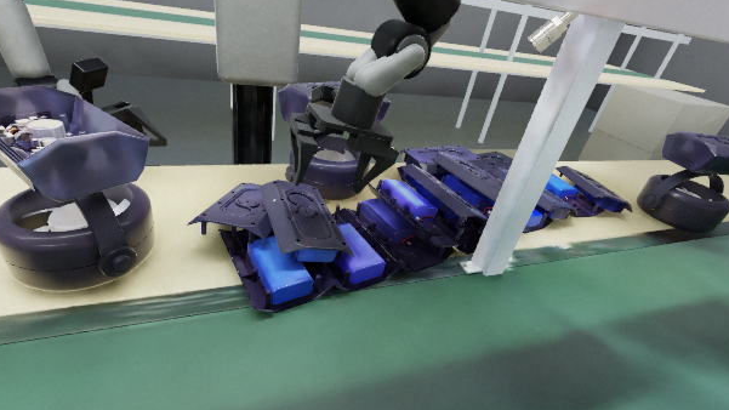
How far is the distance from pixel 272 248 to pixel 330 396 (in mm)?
205

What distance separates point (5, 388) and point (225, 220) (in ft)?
0.837

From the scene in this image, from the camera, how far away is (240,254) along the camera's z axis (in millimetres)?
499

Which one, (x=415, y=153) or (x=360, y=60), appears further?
(x=415, y=153)

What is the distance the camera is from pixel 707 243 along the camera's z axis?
2.604 feet

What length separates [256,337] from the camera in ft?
1.323

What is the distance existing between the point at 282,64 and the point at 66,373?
643 mm

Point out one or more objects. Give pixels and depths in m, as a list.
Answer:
- dark rectangular cover (308, 226): 0.501 m
- finished fan (676, 195): 0.807 m
- dark rectangular casing (243, 215): 0.499 m

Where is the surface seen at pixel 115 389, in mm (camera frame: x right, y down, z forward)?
(-233, 173, 330)

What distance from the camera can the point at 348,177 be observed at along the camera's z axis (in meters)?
0.656

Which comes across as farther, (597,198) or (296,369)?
(597,198)

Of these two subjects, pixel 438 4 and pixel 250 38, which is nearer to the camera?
pixel 438 4

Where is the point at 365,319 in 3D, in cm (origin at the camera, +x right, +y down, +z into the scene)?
(0.1, 14.5, 45.3)

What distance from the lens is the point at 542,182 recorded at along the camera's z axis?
1.605 feet

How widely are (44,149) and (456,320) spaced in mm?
483

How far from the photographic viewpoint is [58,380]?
0.328 meters

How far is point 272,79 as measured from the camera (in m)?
0.777

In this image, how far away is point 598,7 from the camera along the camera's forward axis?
34.7 cm
